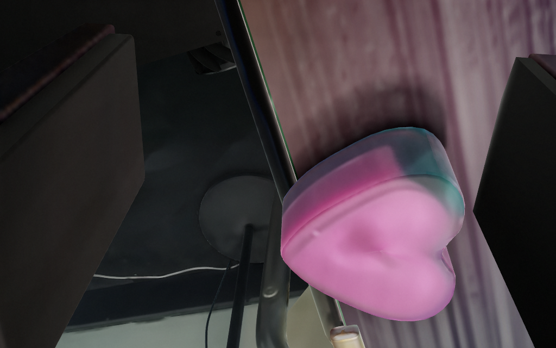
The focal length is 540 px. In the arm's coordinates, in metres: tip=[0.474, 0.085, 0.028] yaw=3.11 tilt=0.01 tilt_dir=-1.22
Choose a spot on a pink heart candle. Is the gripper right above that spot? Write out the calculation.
Pink heart candle: at (413, 201)
Going straight down, the gripper lands at: (314, 22)
Offset right in the picture: about 0.025 m
Offset up in the picture: about -0.032 m
Picture right, in the arm's axes = (cos(yaw), sin(yaw)) = (cos(3.11), sin(3.11)) = (-1.000, 0.032)
Picture up, in the arm's axes = (-sin(yaw), cos(yaw)) = (-0.032, -1.000)
Move = offset right * picture right + offset up * picture up = 0.025 * (-1.000, 0.032) + (-0.032) * (-0.032, -1.000) = (-0.024, 0.033) m
Target = tip + move = (0.474, 0.085) + (-0.024, 0.033) = (0.450, 0.118) m
Distance to move = sqrt((-0.024)^2 + 0.033^2) = 0.041 m
Lined up (within 0.02 m)? 0.041 >= 0.02, so no
